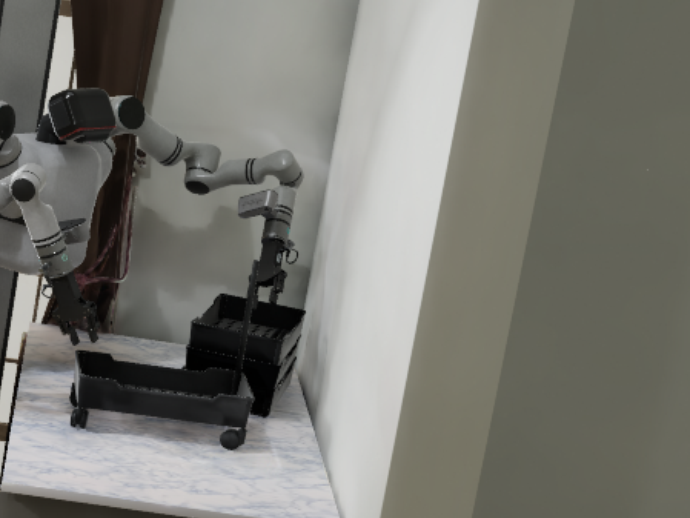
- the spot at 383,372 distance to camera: 3.78m
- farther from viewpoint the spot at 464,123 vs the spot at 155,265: the spot at 155,265
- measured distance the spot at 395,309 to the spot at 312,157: 1.29m
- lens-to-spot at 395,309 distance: 3.75m
